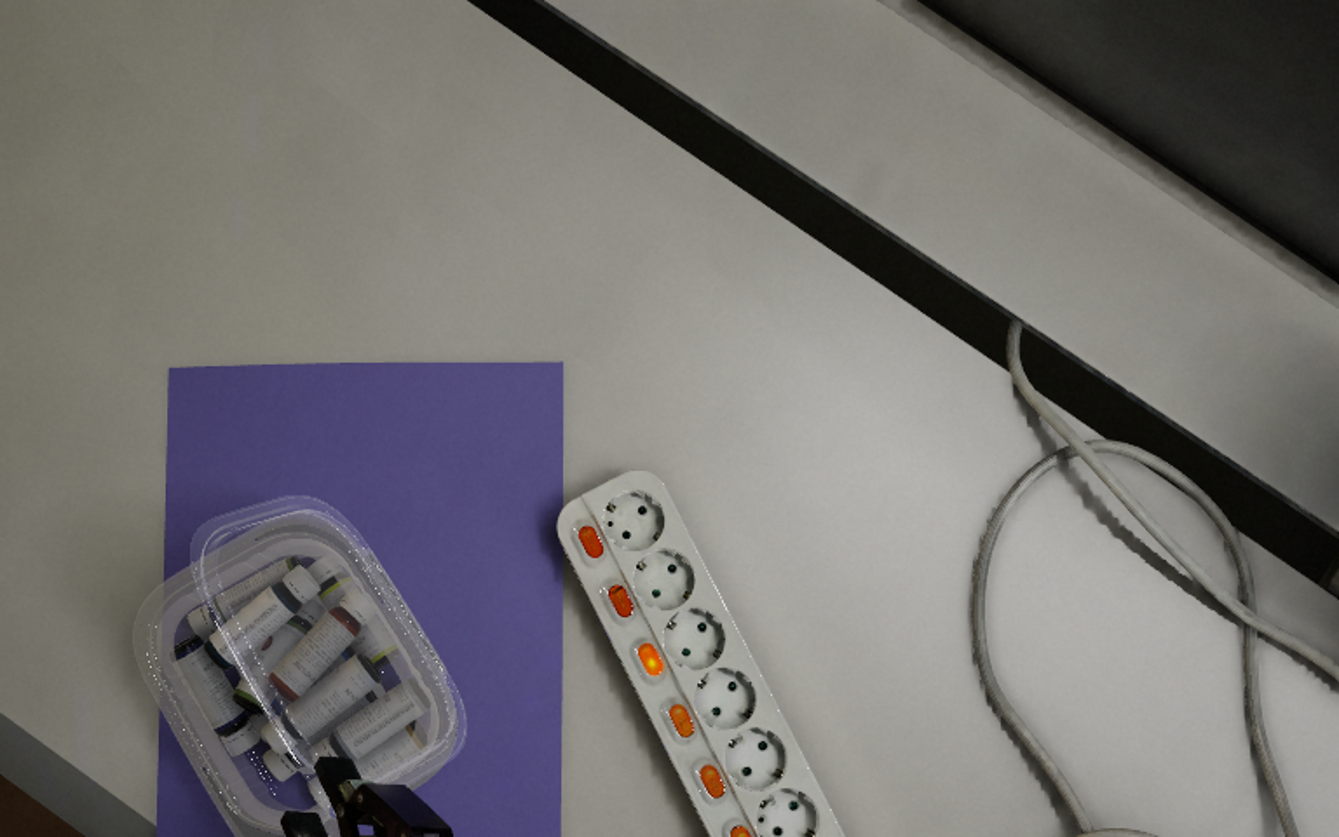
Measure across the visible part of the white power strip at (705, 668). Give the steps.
True span ≈ 7.5 cm
Endpoints: (641, 702), (747, 647)
Span in pixels = √((747 − 641)² + (702 − 647)²) = 119 px
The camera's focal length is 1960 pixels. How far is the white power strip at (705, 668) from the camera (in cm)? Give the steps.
Distance from the camera = focal length × true span / span in pixels = 1960 × 7.5 / 119 = 123.5 cm
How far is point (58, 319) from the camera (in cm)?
130.1
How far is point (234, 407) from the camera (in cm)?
129.2
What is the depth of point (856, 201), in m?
1.309
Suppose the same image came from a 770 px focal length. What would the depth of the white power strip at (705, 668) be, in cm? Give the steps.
Distance from the camera = focal length × true span / span in pixels = 770 × 7.5 / 119 = 48.5 cm
